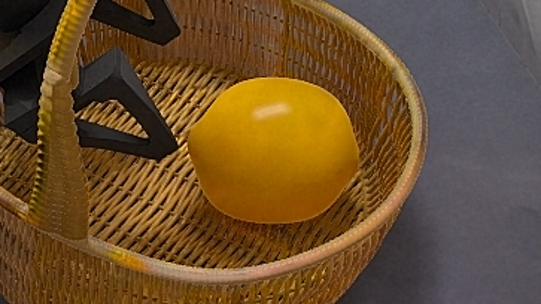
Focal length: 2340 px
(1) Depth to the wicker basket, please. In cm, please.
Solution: The distance from the camera to the wicker basket is 114.5cm.
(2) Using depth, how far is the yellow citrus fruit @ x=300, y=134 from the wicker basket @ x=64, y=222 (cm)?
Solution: From the yellow citrus fruit @ x=300, y=134 to the wicker basket @ x=64, y=222 it is 14.4cm.
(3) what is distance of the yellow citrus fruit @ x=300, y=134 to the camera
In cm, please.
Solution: In camera coordinates, the yellow citrus fruit @ x=300, y=134 has a depth of 122.5cm.
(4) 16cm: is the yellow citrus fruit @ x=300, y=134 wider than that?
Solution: no
